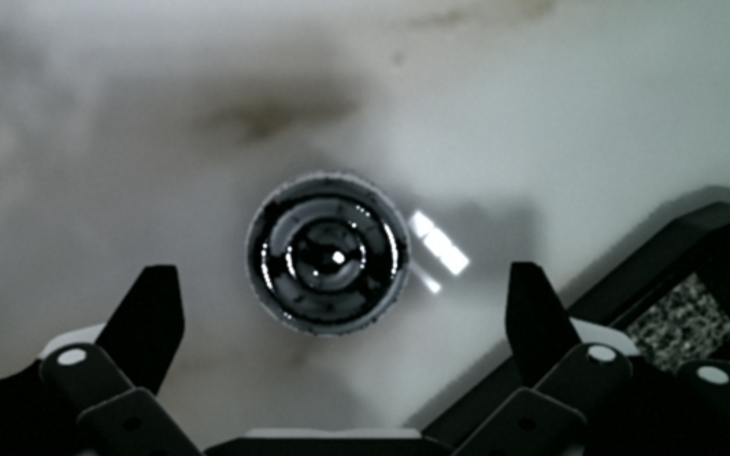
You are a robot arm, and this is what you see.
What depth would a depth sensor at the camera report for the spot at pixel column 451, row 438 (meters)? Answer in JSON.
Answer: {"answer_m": 0.194}
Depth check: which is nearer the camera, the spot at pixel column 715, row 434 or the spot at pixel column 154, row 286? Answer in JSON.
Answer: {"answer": "spot at pixel column 715, row 434"}
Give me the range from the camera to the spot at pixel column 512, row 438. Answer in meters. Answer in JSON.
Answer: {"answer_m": 0.094}
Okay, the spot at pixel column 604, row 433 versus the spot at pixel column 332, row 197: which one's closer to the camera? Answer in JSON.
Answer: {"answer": "spot at pixel column 604, row 433"}
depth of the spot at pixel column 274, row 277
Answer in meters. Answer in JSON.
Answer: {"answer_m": 0.190}
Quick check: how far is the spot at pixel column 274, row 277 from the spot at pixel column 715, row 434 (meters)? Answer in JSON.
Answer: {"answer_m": 0.124}
